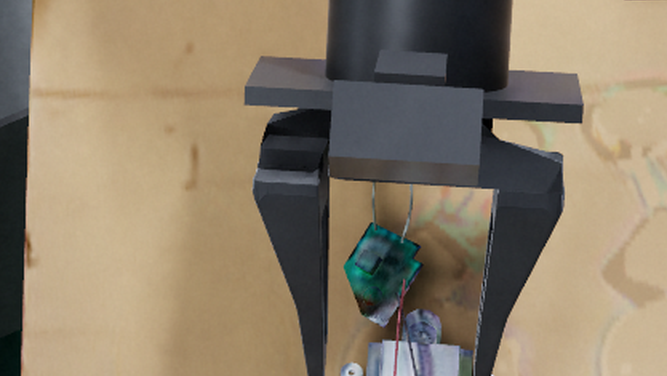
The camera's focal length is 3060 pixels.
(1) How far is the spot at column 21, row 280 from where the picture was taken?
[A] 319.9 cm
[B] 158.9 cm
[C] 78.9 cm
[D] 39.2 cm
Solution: [B]
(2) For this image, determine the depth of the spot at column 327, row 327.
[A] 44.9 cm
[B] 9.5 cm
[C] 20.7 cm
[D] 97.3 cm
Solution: [D]
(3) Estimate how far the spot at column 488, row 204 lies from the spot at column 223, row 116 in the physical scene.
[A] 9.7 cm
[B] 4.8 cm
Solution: [A]
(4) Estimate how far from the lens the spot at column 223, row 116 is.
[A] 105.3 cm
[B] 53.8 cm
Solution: [A]
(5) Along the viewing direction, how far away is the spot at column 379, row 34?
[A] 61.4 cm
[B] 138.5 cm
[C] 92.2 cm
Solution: [C]
